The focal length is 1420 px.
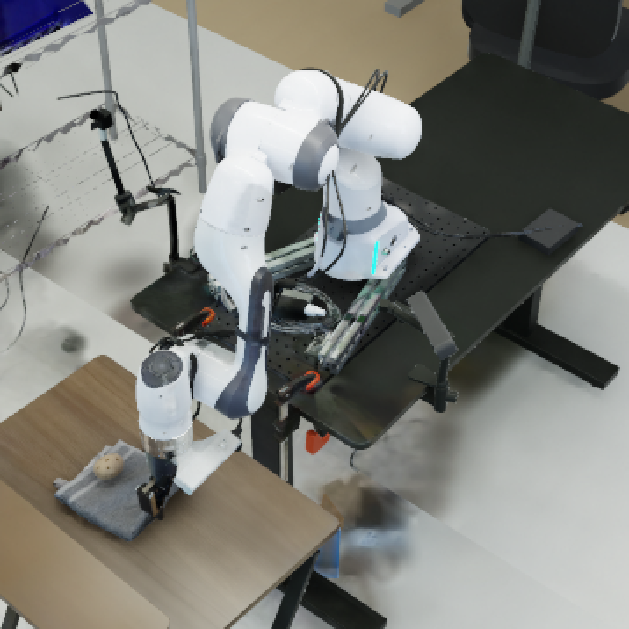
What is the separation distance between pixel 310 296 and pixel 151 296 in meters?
0.326

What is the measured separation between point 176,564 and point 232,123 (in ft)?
2.480

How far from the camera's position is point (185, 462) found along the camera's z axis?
7.707 ft

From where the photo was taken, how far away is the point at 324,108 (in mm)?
2321

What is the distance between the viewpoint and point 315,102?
2310 millimetres

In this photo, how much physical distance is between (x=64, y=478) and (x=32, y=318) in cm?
140.6

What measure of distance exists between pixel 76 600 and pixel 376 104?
98.5cm

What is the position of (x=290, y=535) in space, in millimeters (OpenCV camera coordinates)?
(-41, 385, 2481)

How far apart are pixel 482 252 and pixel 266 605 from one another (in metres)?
0.955

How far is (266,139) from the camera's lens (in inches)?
88.84

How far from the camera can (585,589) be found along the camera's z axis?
324.8 centimetres

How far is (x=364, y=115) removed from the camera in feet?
8.095

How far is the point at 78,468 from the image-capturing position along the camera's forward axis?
2589mm

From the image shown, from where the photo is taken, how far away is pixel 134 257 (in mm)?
4099

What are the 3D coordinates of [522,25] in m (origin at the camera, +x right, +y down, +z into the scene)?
(0.569, -0.790, 3.869)

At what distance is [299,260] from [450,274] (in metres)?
0.310

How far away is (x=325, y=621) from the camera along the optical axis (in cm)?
312.0

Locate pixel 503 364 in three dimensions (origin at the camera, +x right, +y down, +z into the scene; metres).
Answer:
(0.506, 0.134, 3.783)
